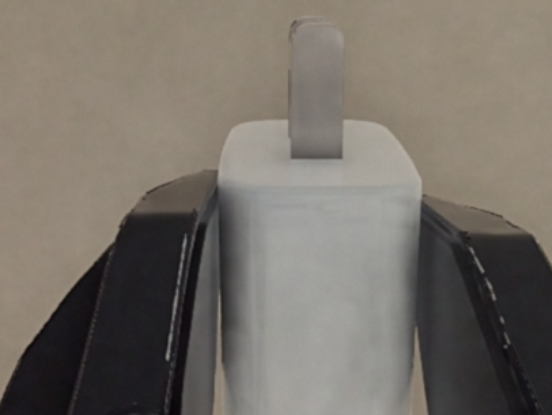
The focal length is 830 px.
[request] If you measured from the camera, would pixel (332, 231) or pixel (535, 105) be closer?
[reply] Pixel (332, 231).
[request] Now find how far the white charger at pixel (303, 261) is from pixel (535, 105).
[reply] 0.090 m.
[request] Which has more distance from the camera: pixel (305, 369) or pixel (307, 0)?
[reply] Pixel (307, 0).
